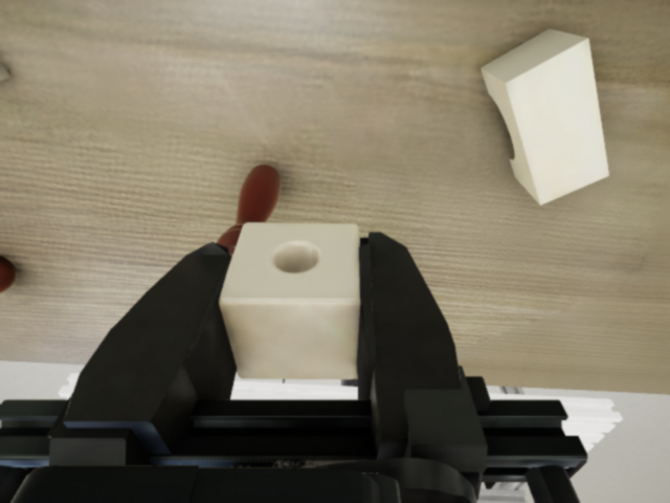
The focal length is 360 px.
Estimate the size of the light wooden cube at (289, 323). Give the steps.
Physical span ≈ 3.9 cm
Edge pixels: (289, 223), (289, 379)
Span in the image = 379 − 223 = 156 px
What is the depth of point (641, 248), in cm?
21.8
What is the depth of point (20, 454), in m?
0.058
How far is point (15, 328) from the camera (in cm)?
26.3
